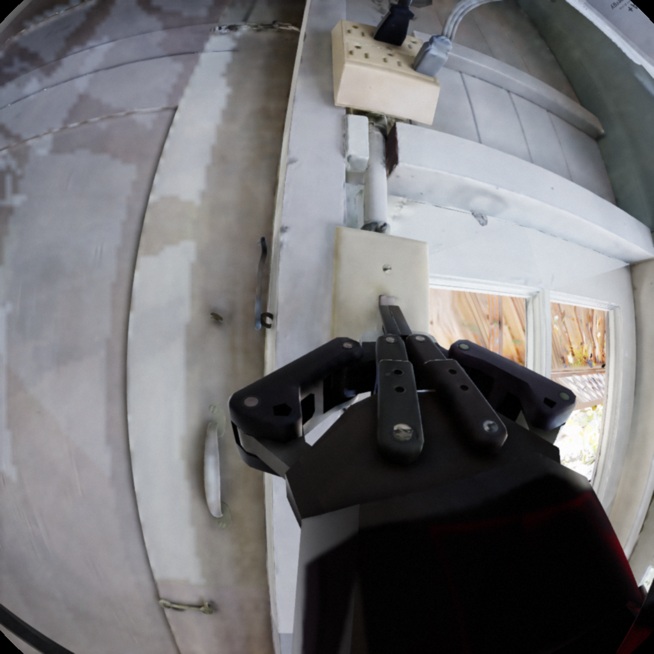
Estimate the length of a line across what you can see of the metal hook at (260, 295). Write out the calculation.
Actual size: about 6.1 cm
Edges: (259, 329), (262, 236)
Size in the image = sqrt((262 - 259)^2 + (329 - 236)^2) = 93 px
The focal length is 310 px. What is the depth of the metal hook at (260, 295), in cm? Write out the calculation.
Distance from the camera = focal length * actual size / size in the image = 310 * 6.1 / 93 = 20.3 cm
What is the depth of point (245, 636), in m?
0.215
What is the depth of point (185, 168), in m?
0.240
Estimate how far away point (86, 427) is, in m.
0.211
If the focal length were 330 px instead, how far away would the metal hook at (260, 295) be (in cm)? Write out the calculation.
Distance from the camera = focal length * actual size / size in the image = 330 * 6.1 / 93 = 21.6 cm
